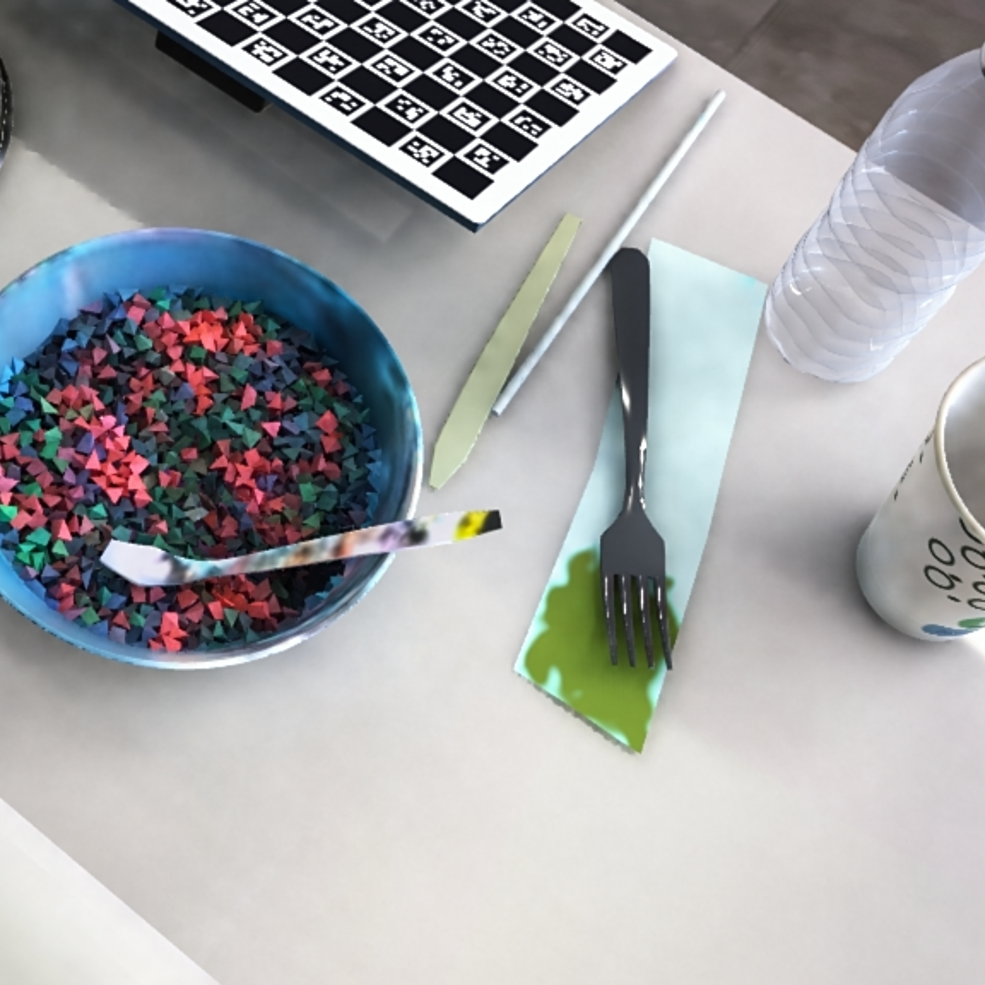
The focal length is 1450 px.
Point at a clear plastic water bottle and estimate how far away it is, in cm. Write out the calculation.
Position in the image: (852, 300)
Endpoints: (844, 174), (979, 264)
Size in pixels = sqrt((979 - 844)^2 + (264 - 174)^2) = 162 px
Actual size: about 6.0 cm
Depth = focal length * actual size / size in pixels = 1450 * 6.0 / 162 = 53.7 cm
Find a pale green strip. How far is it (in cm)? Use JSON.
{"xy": [500, 349], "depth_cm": 62.4}
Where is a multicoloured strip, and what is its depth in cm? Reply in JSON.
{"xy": [442, 529], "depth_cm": 51.0}
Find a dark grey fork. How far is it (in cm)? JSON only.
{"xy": [647, 556], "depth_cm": 58.7}
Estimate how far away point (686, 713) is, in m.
0.57
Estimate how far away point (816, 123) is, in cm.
178.1
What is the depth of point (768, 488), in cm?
60.9
